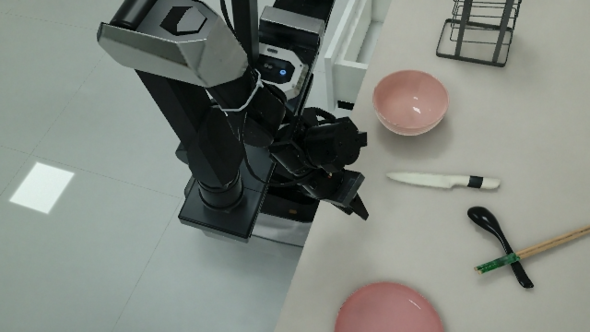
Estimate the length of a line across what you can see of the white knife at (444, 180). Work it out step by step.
Physical size ≈ 20.0 cm
Edges: (388, 177), (499, 184)
Apparent size = √((499 − 388)² + (184 − 177)²) = 111 px
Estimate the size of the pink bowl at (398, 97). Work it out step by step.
Physical size ≈ 15.0 cm
Edges: (378, 117), (443, 84)
Apparent size = √((443 − 378)² + (117 − 84)²) = 73 px
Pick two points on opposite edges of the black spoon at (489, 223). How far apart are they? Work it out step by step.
Physical size ≈ 8.7 cm
Edges: (472, 206), (508, 243)
Apparent size = √((508 − 472)² + (243 − 206)²) = 52 px
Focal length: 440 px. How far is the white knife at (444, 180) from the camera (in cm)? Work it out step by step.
Depth = focal length × physical size / apparent size = 440 × 20.0 / 111 = 79.3 cm
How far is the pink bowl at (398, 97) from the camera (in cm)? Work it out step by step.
Depth = focal length × physical size / apparent size = 440 × 15.0 / 73 = 90.4 cm
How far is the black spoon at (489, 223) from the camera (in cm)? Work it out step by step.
Depth = focal length × physical size / apparent size = 440 × 8.7 / 52 = 73.6 cm
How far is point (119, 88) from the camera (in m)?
2.176
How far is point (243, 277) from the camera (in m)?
1.618
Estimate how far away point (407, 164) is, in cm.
87.1
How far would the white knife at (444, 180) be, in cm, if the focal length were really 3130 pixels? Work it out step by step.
Depth = focal length × physical size / apparent size = 3130 × 20.0 / 111 = 564.0 cm
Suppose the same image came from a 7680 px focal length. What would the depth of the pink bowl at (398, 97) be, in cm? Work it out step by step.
Depth = focal length × physical size / apparent size = 7680 × 15.0 / 73 = 1578.1 cm
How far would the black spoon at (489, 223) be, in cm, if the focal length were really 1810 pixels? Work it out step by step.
Depth = focal length × physical size / apparent size = 1810 × 8.7 / 52 = 302.8 cm
